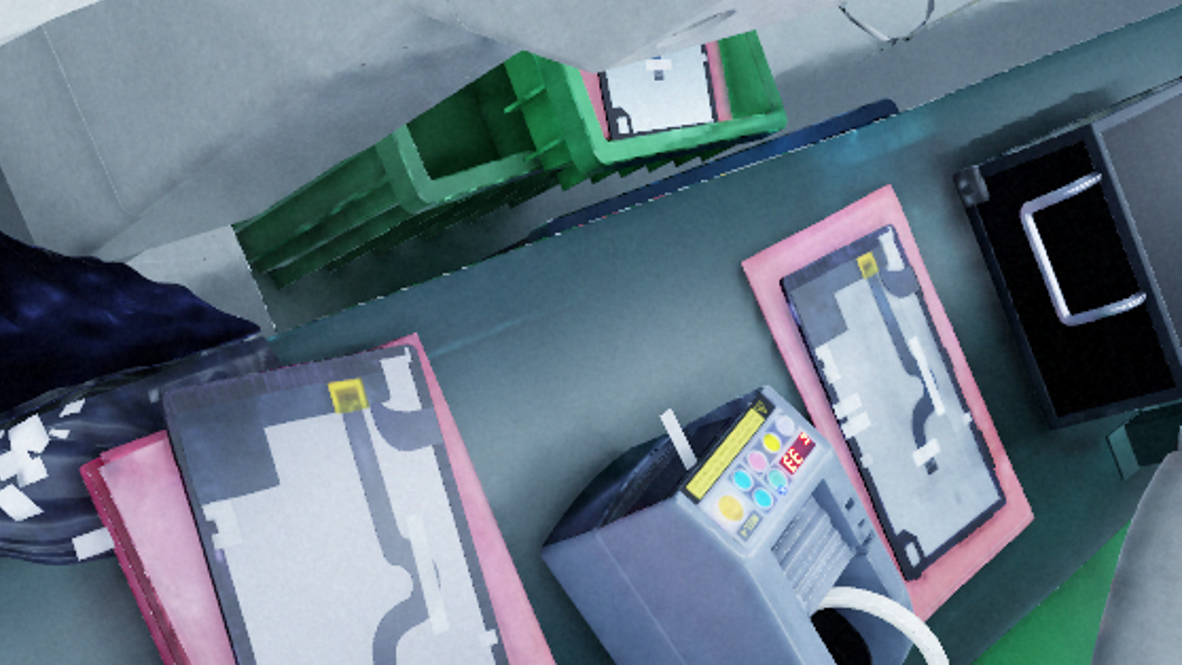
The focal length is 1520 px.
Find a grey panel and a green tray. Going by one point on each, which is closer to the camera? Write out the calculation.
Grey panel: pixel (899, 403), depth ≈ 110.3 cm
Green tray: pixel (581, 149), depth ≈ 142.8 cm
Comparison: 110.3 < 142.8
Answer: grey panel
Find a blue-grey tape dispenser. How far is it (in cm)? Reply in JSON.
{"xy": [704, 566], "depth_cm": 79.2}
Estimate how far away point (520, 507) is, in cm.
87.2
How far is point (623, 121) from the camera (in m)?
1.528
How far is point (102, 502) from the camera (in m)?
0.697
